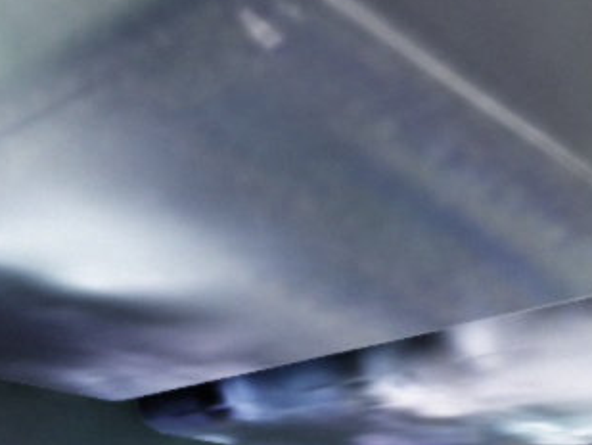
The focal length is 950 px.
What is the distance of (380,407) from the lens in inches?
11.64

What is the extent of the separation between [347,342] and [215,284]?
60 mm

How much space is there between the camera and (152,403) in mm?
319

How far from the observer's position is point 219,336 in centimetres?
24.3

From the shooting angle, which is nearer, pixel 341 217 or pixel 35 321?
pixel 341 217

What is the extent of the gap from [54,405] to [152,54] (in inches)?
8.06

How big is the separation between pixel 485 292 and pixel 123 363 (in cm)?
10.4

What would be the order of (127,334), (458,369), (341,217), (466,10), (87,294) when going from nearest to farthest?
(466,10) → (341,217) → (87,294) → (127,334) → (458,369)

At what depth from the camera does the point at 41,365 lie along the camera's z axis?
0.26 meters

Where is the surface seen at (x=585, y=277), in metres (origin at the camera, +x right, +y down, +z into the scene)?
(0.061, 0.011, 0.212)

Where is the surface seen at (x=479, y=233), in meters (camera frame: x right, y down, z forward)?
(0.034, 0.002, 0.185)

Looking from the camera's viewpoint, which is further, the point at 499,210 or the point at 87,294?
the point at 87,294

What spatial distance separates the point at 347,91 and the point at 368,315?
107 millimetres

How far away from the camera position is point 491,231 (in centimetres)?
18.4

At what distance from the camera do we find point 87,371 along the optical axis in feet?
0.89

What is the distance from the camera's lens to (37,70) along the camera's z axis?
0.451 feet

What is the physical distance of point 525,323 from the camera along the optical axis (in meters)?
0.25

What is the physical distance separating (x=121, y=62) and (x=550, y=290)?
0.13 m

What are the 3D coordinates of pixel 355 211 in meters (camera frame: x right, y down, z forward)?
(0.010, -0.002, 0.172)

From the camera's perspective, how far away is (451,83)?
14.3cm

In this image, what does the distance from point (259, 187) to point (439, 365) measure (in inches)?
4.71

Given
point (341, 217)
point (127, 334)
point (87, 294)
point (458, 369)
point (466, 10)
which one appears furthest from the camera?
point (458, 369)

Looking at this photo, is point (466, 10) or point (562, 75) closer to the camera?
point (466, 10)
